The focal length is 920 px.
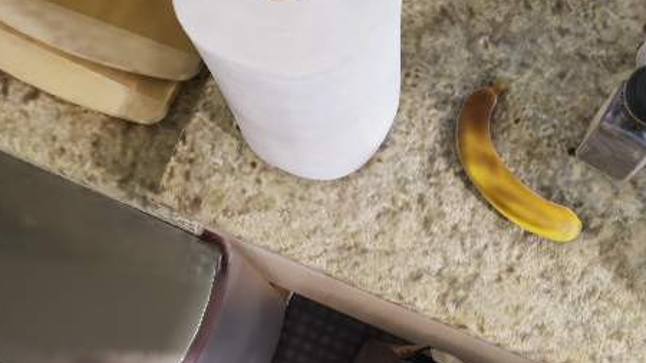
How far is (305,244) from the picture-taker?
858 mm

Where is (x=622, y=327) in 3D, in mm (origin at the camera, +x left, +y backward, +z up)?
(-270, -819, -132)

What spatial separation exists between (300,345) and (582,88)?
1.03 metres

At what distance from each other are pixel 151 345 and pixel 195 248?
0.422ft

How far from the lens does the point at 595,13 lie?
89.0 centimetres

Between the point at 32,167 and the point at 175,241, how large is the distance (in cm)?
21.7

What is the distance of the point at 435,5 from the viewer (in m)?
0.90

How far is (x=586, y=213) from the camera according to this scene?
2.774ft

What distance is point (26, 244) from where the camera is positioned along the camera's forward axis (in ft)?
3.94

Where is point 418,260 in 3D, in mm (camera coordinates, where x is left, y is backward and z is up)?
(-88, -847, -73)

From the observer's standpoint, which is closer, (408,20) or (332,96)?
(332,96)

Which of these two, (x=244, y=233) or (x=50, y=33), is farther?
(x=50, y=33)

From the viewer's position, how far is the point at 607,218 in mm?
843

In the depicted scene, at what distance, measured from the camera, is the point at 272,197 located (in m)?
0.87

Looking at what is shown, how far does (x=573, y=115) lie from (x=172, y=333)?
0.57 m

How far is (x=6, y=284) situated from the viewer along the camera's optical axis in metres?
1.19

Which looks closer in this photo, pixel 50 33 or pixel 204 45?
pixel 204 45
